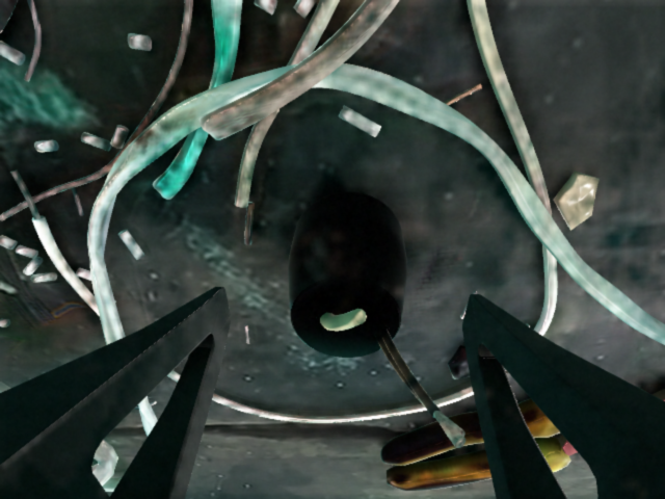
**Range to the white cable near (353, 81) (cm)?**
9.7cm

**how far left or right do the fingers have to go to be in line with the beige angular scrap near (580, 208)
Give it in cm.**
Right: 7.9cm

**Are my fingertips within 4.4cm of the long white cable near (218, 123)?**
Nope

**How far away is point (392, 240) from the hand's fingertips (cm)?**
2.5cm

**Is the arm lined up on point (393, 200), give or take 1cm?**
Nope

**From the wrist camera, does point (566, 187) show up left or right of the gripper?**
Right

